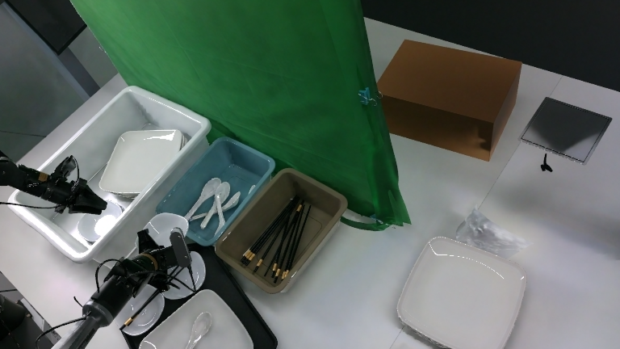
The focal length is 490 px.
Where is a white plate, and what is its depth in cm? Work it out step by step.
Position in the image: (476, 304)
Edge pixels: (443, 345), (481, 249)
Apparent size = sqrt((481 - 443)**2 + (345 - 249)**2) = 103 px
Physical size ~ 23.8 cm
Distance from the camera = focal length * physical size / apparent size = 490 * 23.8 / 103 = 113.2 cm
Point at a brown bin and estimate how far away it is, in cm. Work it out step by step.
Position in the image: (282, 190)
Edge pixels: (244, 276), (319, 182)
Apparent size = sqrt((319 - 244)**2 + (276 - 182)**2) = 120 px
Physical size ~ 30.7 cm
Distance from the camera = focal length * physical size / apparent size = 490 * 30.7 / 120 = 125.4 cm
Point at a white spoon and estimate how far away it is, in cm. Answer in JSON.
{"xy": [203, 325], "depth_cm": 120.7}
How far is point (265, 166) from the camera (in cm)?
140.0
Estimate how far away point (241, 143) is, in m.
1.427
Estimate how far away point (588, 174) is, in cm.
123.6
